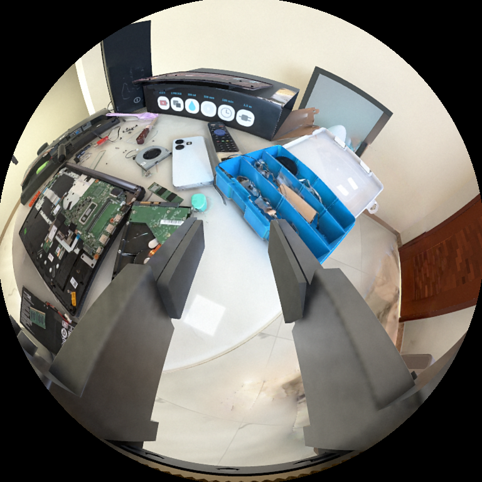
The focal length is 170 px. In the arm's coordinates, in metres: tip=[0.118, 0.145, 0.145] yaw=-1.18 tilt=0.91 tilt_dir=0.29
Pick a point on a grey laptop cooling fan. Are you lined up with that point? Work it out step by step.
Grey laptop cooling fan: pixel (156, 156)
Going straight down, the gripper lands at: (221, 286)
Offset right in the picture: about -0.162 m
Offset up in the picture: about 0.252 m
Picture right, in the arm's axes = (cos(yaw), sin(yaw)) = (cos(-1.18), sin(-1.18)) = (0.381, -0.925)
Picture up, in the arm's axes = (-sin(yaw), cos(yaw)) = (0.925, 0.381)
Move = offset right * picture right + offset up * picture up = -0.162 * (0.381, -0.925) + 0.252 * (0.925, 0.381) = (0.171, 0.246) m
Target = tip + move = (0.118, 0.145) + (0.171, 0.246) = (0.289, 0.391) m
Distance to move = sqrt(0.171^2 + 0.246^2) = 0.300 m
Lined up (within 0.02 m)? 0.300 >= 0.02, so no
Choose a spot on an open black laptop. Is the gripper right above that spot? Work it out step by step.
Open black laptop: pixel (72, 234)
Going straight down, the gripper lands at: (221, 286)
Offset right in the picture: about -0.282 m
Offset up in the picture: about 0.050 m
Picture right, in the arm's axes = (cos(yaw), sin(yaw)) = (cos(-1.18), sin(-1.18)) = (0.381, -0.925)
Picture up, in the arm's axes = (-sin(yaw), cos(yaw)) = (0.925, 0.381)
Move = offset right * picture right + offset up * picture up = -0.282 * (0.381, -0.925) + 0.050 * (0.925, 0.381) = (-0.061, 0.280) m
Target = tip + move = (0.118, 0.145) + (-0.061, 0.280) = (0.057, 0.425) m
Distance to move = sqrt((-0.061)^2 + 0.280^2) = 0.287 m
Lined up (within 0.02 m)? 0.287 >= 0.02, so no
